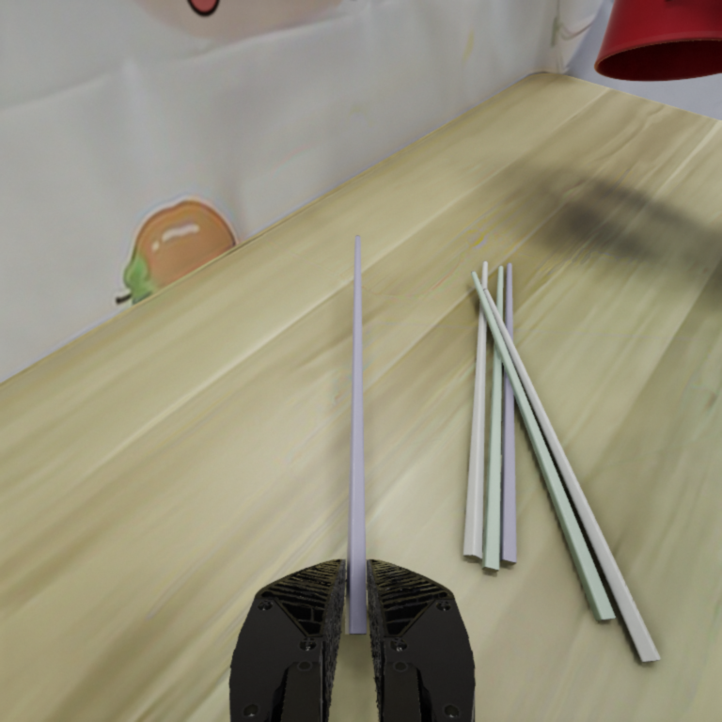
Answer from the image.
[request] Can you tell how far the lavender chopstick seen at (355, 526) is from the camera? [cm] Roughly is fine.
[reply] approx. 19 cm
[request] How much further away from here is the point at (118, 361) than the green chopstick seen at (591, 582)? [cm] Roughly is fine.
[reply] approx. 9 cm
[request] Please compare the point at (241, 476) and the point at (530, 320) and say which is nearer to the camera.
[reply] the point at (241, 476)
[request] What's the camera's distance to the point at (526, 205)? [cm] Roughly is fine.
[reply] approx. 41 cm
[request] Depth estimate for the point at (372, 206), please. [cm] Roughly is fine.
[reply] approx. 41 cm
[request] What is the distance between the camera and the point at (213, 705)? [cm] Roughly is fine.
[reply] approx. 19 cm
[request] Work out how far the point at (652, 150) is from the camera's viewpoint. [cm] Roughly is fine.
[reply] approx. 48 cm
